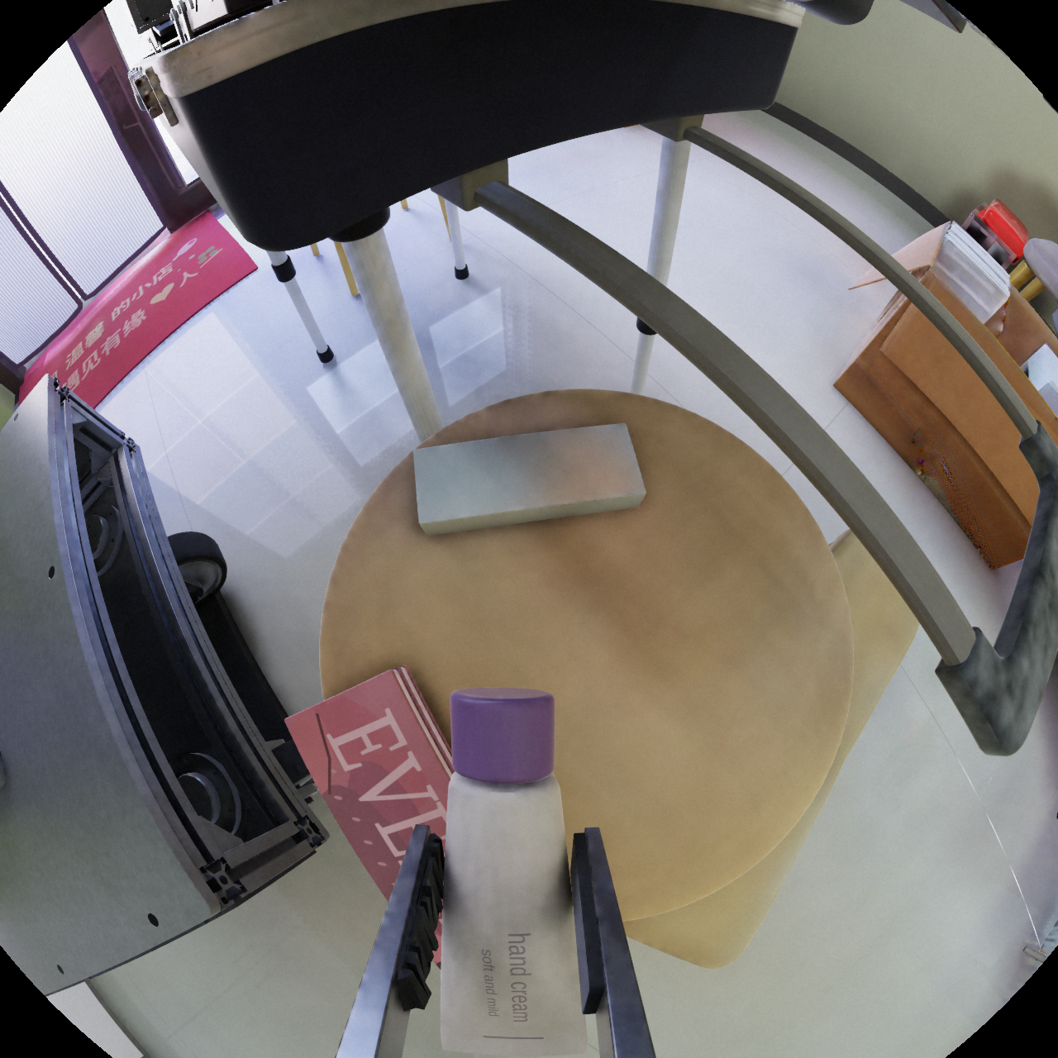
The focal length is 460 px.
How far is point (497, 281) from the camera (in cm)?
82.9
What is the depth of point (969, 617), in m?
0.60
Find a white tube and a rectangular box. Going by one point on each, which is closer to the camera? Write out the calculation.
White tube: at (530, 961), depth ≈ 8.6 cm
Rectangular box: at (499, 493), depth ≈ 22.8 cm
Comparison: 8.6 < 22.8
Closer: white tube
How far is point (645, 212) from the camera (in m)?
0.92
